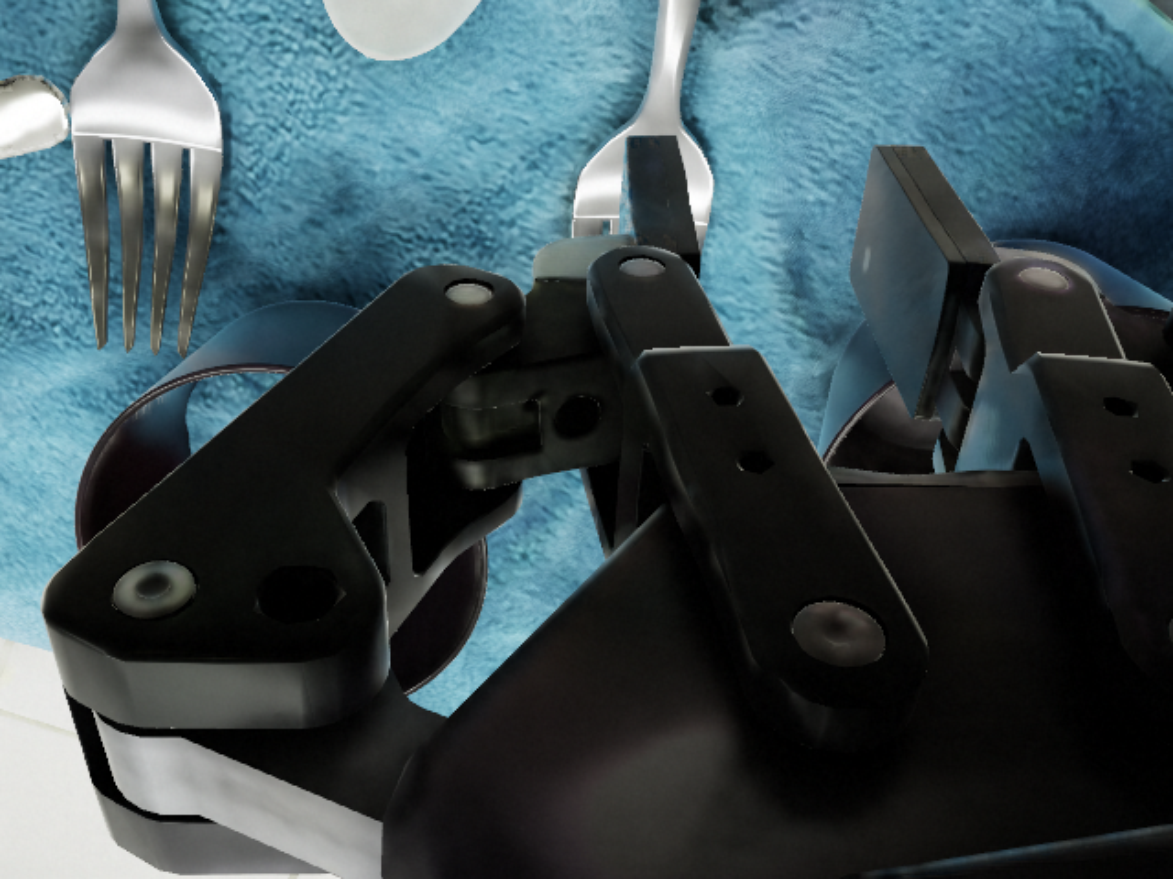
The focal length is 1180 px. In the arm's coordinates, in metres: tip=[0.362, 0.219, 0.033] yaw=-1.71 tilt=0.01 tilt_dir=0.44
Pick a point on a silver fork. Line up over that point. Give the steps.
Silver fork: pixel (118, 107)
Going straight down, the gripper lands at: (709, 37)
Offset right in the picture ≈ -0.119 m
Offset up in the picture ≈ -0.019 m
Picture right, in the arm's axes = (cos(yaw), sin(yaw)) = (cos(-1.71), sin(-1.71)) = (-0.139, -0.990)
Picture up, in the arm's axes = (-sin(yaw), cos(yaw)) = (0.990, -0.139)
Move = offset right × picture right + offset up × picture up = -0.119 × (-0.139, -0.990) + (-0.019) × (0.990, -0.139) = (-0.002, 0.120) m
Target = tip + move = (0.362, 0.219) + (-0.002, 0.120) = (0.360, 0.339) m
Distance to move = √((-0.002)² + 0.120²) = 0.120 m
Lined up before moving (within 0.02 m)? 0.120 ≥ 0.02, so no
